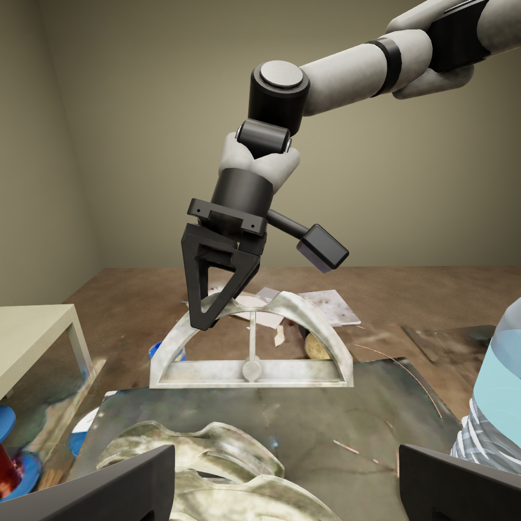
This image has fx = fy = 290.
(1) Teleop check — nudging the hand 0.1 m forward, would it still be short of point [306, 374]? Yes or no?
Solution: yes
(2) Should the TCP slide left or right to align with point [375, 73]?
Solution: right
(3) In the direction the gripper is pointing, how far off is point [375, 73], in m?
Solution: 0.259
(4) How far does the hand need to go straight ahead to be even with point [138, 448], in m?
Solution: 0.188
(5) From the jaws, how far left or right is point [138, 448], in m? Positive means left.
Solution: 0.117
(6) Relative to my gripper, is point [306, 374] on the left or the right?
Solution: right
(7) Which vertical way does the arm shift, in its camera's picture, to aim straight at point [375, 73]?
Solution: up
